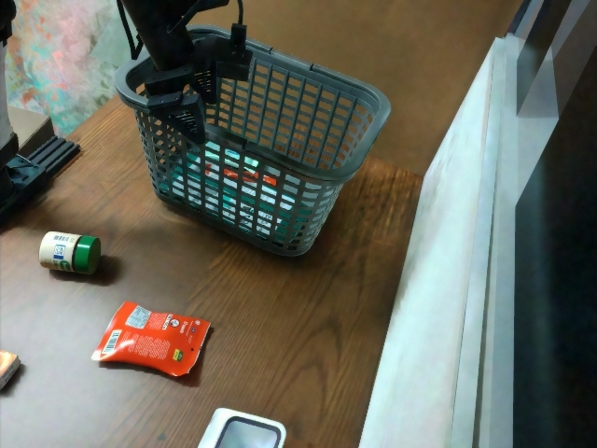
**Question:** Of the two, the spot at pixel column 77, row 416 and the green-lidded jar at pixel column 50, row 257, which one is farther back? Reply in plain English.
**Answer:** It's the green-lidded jar at pixel column 50, row 257.

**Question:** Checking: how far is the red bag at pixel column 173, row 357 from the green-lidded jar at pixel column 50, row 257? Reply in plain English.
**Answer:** The distance is about 0.273 metres.

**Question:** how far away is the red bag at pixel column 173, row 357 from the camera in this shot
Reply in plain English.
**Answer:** It's roughly 0.765 metres from the lens.

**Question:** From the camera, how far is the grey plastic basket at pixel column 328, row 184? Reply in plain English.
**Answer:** Roughly 0.740 metres.

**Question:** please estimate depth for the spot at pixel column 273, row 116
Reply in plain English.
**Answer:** Estimated at 1.277 metres.

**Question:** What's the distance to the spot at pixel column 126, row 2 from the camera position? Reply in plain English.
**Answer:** It's roughly 0.562 metres from the lens.

